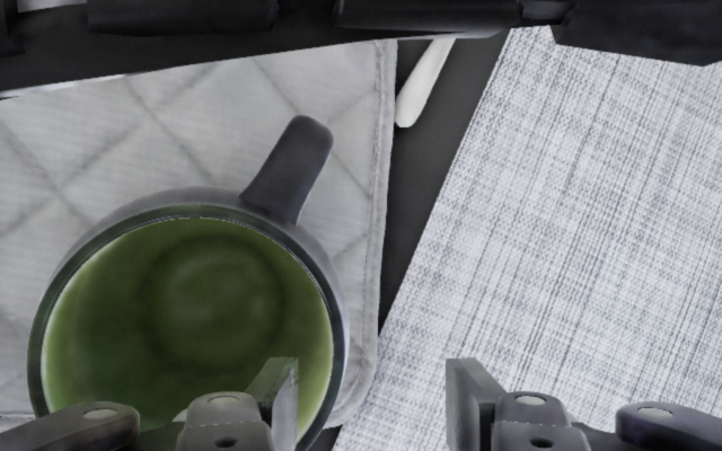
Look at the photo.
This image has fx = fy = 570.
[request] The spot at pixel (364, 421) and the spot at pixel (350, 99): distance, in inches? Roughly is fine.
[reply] 6 in.
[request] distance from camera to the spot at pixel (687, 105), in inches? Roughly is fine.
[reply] 13 in.
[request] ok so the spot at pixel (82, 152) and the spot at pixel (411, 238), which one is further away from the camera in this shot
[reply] The spot at pixel (411, 238).
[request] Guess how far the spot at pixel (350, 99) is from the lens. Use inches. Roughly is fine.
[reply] 11 in.
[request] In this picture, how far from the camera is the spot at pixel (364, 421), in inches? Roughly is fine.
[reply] 12 in.
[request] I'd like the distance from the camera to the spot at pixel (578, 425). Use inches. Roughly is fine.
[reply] 4 in.
